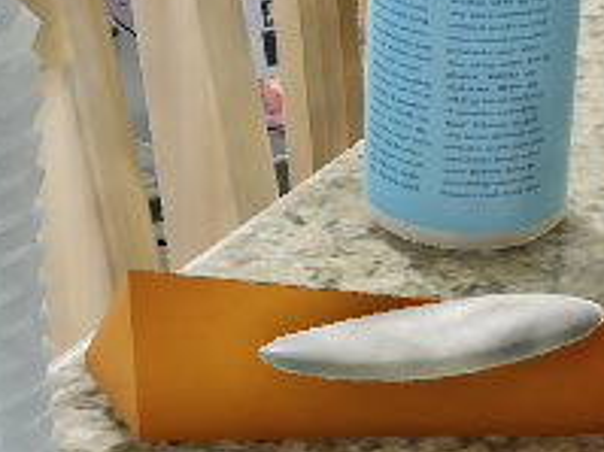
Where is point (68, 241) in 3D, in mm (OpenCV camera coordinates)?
(-87, 6, 883)

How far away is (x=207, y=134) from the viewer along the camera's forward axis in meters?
0.944

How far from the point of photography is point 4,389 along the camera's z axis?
0.245 meters

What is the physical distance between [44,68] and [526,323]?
294mm

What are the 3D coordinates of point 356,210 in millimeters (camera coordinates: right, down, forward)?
(18, -5, 778)

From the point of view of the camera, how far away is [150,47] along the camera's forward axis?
3.091ft

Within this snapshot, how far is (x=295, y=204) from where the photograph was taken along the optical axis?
78.2 centimetres

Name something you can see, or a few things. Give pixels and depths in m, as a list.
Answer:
- orange packet (195, 326): 0.623 m
- soap pump bottle (475, 34): 0.715 m

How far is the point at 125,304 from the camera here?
2.041 ft

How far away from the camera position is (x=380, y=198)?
757mm

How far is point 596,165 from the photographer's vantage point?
0.814m

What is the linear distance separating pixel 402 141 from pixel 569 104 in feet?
0.181

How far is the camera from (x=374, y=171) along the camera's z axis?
0.757 metres
